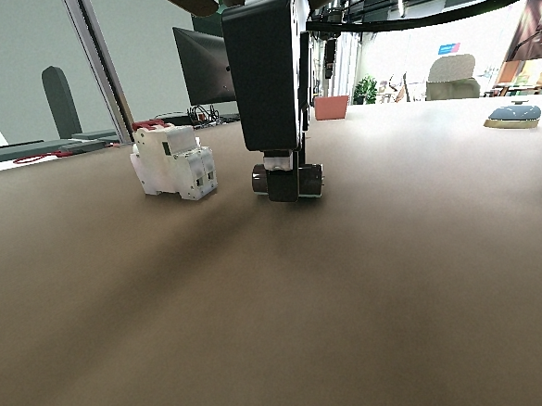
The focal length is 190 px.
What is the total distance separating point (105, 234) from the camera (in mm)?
147

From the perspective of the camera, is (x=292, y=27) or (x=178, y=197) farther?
(x=178, y=197)

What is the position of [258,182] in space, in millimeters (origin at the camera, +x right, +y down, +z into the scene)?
(-12, -19, 170)

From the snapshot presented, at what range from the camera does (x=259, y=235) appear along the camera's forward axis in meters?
0.133

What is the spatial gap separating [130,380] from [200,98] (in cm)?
111.4

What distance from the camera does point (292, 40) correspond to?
0.233 ft

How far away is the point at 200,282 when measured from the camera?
0.335 feet

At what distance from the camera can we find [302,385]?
65 mm

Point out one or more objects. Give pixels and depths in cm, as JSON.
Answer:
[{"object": "white circuit breaker", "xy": [169, 153], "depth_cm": 17.0}, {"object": "pink box", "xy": [332, 103], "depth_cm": 63.7}]

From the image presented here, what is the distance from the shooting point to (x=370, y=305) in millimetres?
87

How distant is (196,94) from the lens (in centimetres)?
93.5

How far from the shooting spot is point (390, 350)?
0.072 metres

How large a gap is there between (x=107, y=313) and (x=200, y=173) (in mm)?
123

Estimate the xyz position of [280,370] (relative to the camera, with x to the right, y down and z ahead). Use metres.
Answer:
(0.003, 0.057, 0.068)

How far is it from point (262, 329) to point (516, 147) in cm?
38.5

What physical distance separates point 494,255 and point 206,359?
14.8cm

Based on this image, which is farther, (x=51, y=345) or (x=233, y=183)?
(x=233, y=183)

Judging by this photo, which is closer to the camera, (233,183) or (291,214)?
(291,214)
